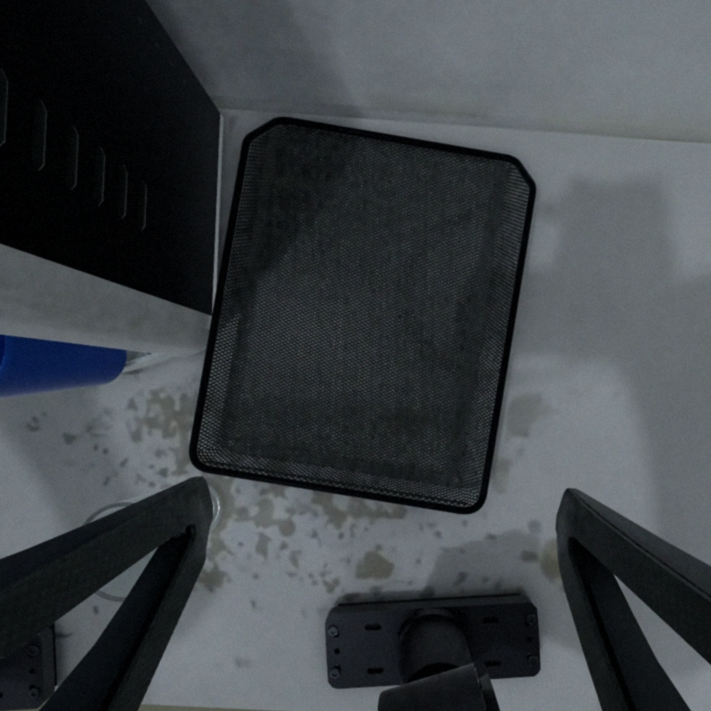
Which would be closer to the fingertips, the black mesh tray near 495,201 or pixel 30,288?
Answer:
pixel 30,288
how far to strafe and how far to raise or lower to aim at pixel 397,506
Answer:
0.001 m right / 0.189 m down
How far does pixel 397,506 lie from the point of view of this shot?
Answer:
approximately 0.341 m
